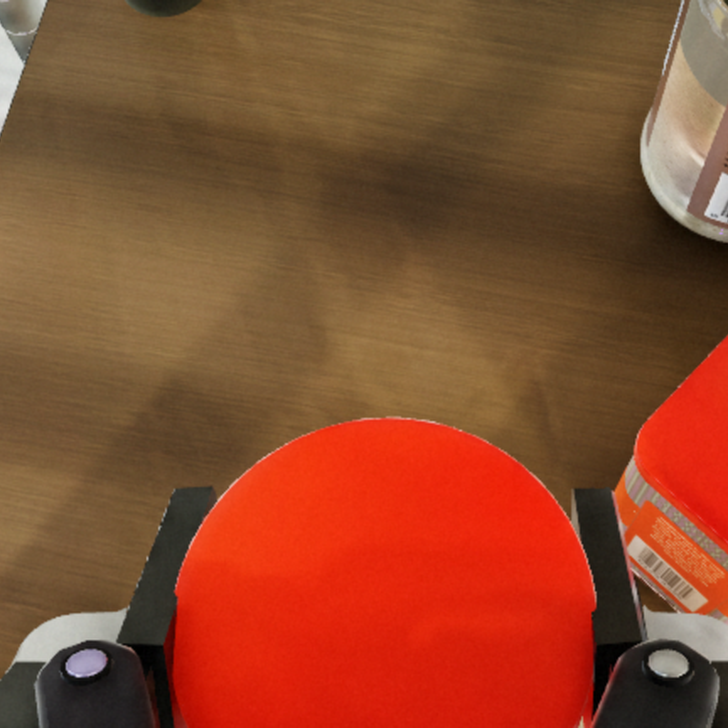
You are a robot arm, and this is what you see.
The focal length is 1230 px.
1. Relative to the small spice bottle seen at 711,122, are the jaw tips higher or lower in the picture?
lower
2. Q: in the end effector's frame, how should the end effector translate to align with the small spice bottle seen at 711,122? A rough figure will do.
right by 7 cm and up by 3 cm
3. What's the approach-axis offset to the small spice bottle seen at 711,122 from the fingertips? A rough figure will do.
around 13 cm
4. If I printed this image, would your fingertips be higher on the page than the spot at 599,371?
no
